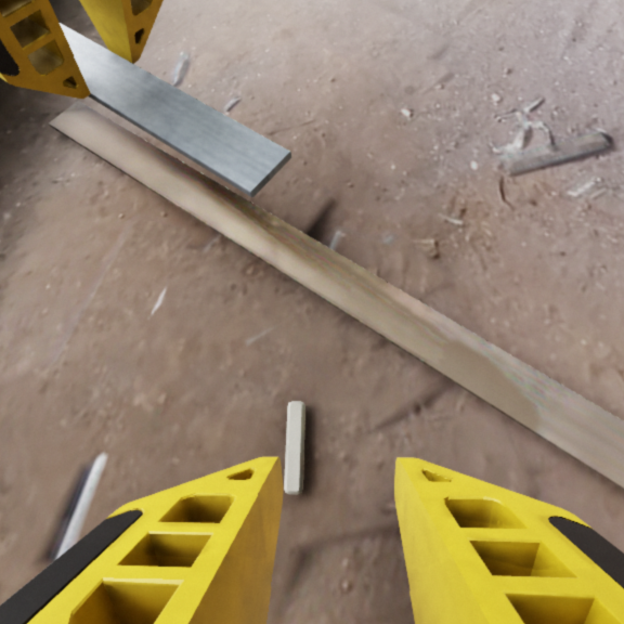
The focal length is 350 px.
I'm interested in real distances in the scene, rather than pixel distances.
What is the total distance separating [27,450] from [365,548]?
144 millimetres

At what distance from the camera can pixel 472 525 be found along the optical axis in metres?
0.068

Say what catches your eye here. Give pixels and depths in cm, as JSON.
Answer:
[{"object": "grey metal strip", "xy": [178, 108], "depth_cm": 14.6}, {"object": "white chalk stick", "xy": [295, 431], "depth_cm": 13.8}, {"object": "long thin brown bar", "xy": [405, 321], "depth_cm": 15.6}]

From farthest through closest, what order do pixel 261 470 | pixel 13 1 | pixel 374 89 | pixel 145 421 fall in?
1. pixel 374 89
2. pixel 145 421
3. pixel 13 1
4. pixel 261 470

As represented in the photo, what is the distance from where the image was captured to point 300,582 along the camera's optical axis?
122 millimetres

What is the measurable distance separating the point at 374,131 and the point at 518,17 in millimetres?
140

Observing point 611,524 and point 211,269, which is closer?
point 611,524

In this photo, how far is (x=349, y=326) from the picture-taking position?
0.160 meters

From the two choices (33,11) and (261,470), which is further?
(33,11)

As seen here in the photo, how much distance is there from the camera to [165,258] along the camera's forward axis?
7.08 inches

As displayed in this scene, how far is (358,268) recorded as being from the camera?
0.550 ft

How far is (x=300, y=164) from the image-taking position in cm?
20.0

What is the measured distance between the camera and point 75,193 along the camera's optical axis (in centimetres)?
20.0

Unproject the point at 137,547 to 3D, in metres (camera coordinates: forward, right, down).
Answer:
(0.054, -0.028, 0.037)

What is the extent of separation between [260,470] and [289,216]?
0.451ft

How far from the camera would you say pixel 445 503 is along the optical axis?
0.216 feet

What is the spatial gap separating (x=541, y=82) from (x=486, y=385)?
0.636ft

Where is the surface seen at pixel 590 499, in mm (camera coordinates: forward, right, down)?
(128, 105, 71)
